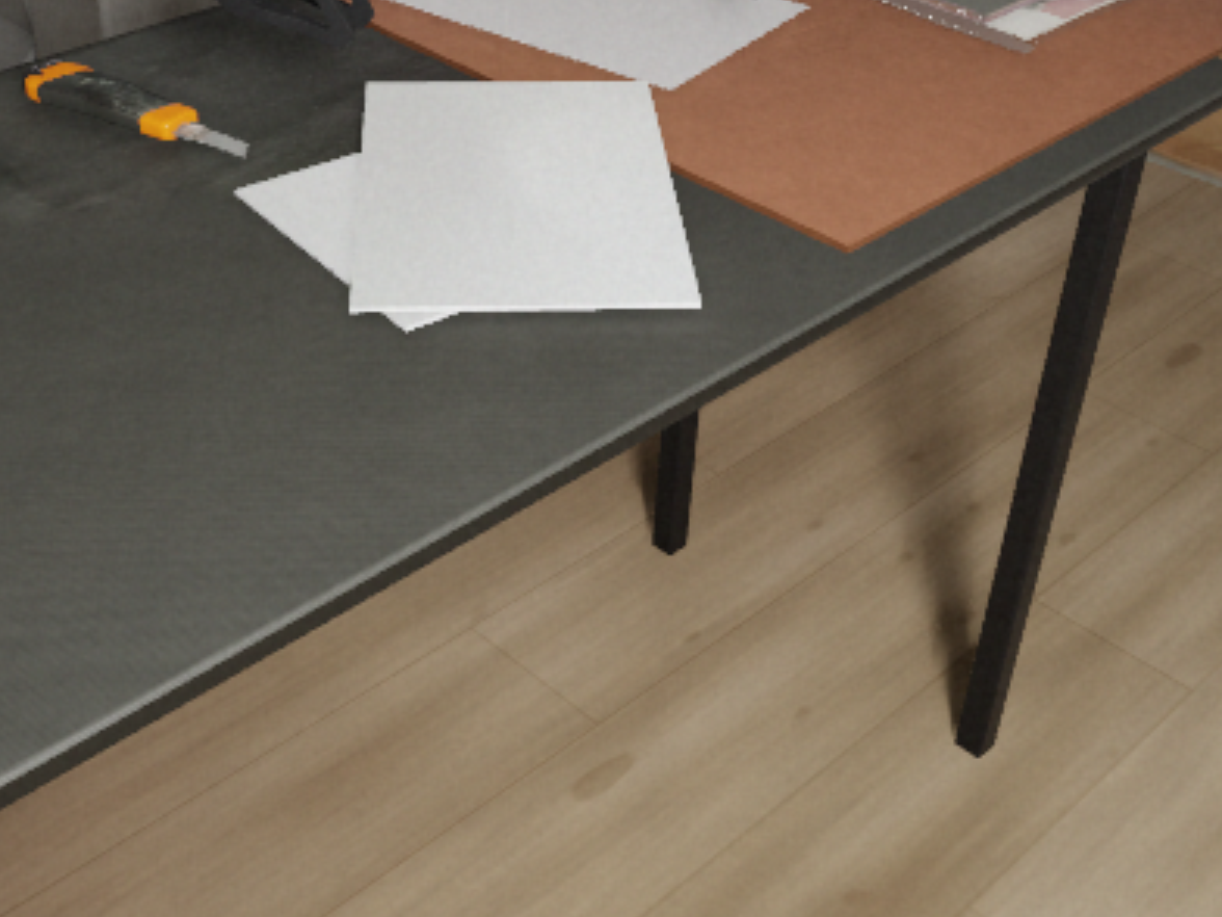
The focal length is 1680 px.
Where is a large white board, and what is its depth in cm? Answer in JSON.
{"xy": [556, 185], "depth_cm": 107.1}
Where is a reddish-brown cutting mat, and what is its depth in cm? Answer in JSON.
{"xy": [858, 145], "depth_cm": 113.6}
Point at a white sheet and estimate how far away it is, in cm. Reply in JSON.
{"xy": [646, 26], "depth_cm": 128.6}
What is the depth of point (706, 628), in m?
1.784
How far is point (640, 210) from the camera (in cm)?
104.6
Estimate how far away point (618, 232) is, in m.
1.024
